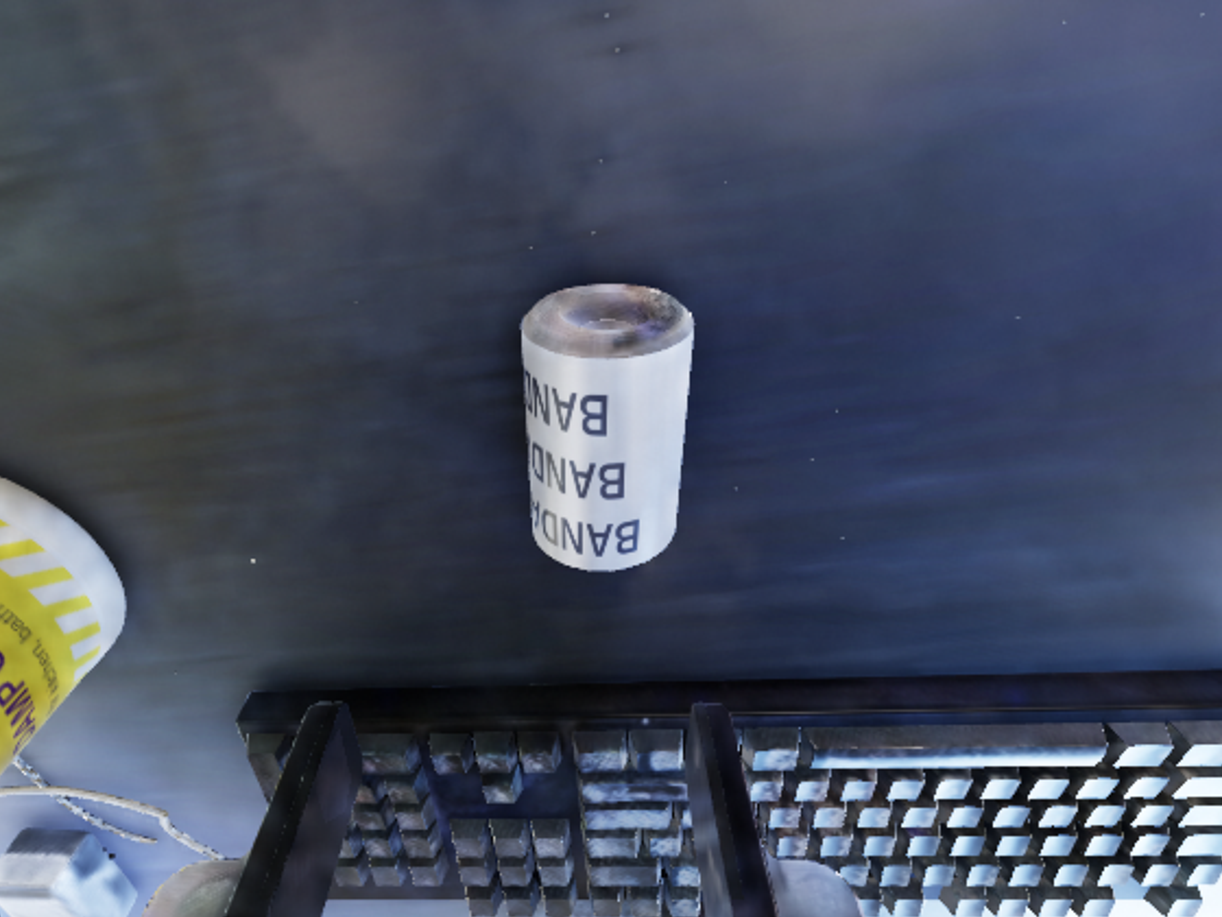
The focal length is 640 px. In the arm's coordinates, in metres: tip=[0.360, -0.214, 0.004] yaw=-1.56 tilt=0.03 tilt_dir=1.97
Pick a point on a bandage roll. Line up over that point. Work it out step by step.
Bandage roll: pixel (609, 450)
Going straight down, the gripper lands at: (546, 503)
Error right in the image: about 0.017 m
Error up in the image: about 0.023 m
Image right, in the arm's axes = (cos(yaw), sin(yaw)) = (cos(-1.56), sin(-1.56)) = (0.011, -1.000)
Image up, in the arm's axes = (-sin(yaw), cos(yaw)) = (1.000, 0.011)
Move = error right * image right + error up * image up = 0.017 * (0.011, -1.000) + 0.023 * (1.000, 0.011) = (0.023, -0.017) m
Target = tip + move = (0.360, -0.214) + (0.023, -0.017) = (0.383, -0.231) m
Length of the move = sqrt(0.023^2 + (-0.017)^2) = 0.029 m
Lined up to begin with (within 0.02 m)? 0.029 >= 0.02, so no
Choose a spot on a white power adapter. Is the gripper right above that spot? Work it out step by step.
White power adapter: pixel (94, 900)
Going straight down, the gripper lands at: (546, 503)
Error right in the image: about -0.266 m
Error up in the image: about -0.291 m
Image right, in the arm's axes = (cos(yaw), sin(yaw)) = (cos(-1.56), sin(-1.56)) = (0.011, -1.000)
Image up, in the arm's axes = (-sin(yaw), cos(yaw)) = (1.000, 0.011)
Move = error right * image right + error up * image up = -0.266 * (0.011, -1.000) + (-0.291) * (1.000, 0.011) = (-0.294, 0.263) m
Target = tip + move = (0.360, -0.214) + (-0.294, 0.263) = (0.066, 0.049) m
Length of the move = sqrt((-0.294)^2 + 0.263^2) = 0.394 m
Lined up (within 0.02 m)? 0.394 >= 0.02, so no
